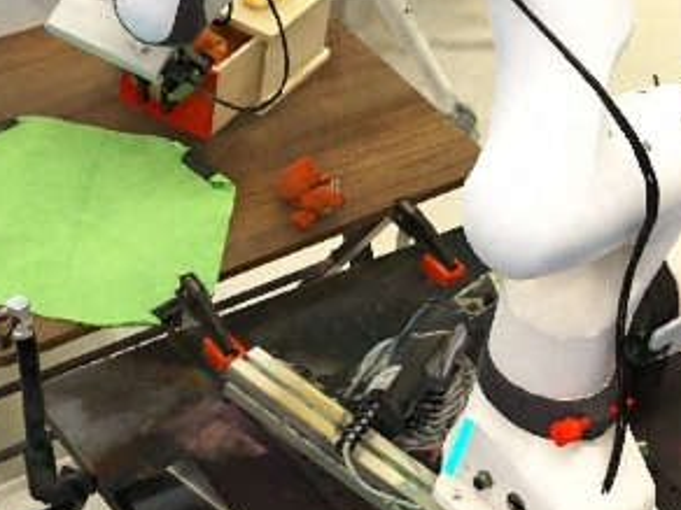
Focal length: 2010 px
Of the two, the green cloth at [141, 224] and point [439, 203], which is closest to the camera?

the green cloth at [141, 224]

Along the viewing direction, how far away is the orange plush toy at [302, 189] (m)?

2.11 m

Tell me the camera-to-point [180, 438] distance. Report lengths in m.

1.86 m

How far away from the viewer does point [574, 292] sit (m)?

1.63 m

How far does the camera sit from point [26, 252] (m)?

2.02 m

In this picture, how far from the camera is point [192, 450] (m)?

1.85 m

